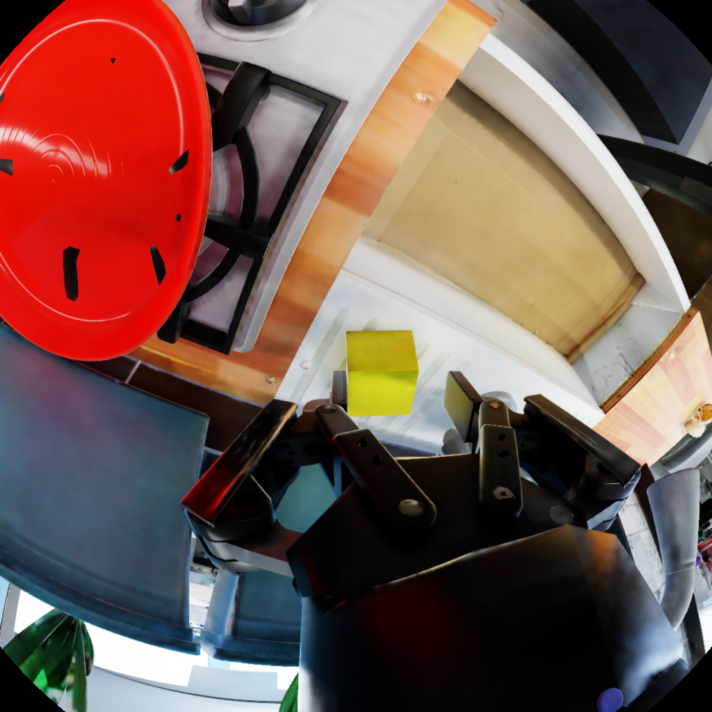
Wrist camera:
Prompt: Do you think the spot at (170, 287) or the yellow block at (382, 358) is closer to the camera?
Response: The spot at (170, 287)

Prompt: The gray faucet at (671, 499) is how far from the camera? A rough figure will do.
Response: Approximately 4 inches

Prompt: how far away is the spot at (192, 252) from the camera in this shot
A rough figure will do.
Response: Approximately 4 inches

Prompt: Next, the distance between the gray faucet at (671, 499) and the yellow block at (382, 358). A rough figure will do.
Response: Approximately 8 inches

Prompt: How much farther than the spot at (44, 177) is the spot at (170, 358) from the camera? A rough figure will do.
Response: Approximately 5 inches

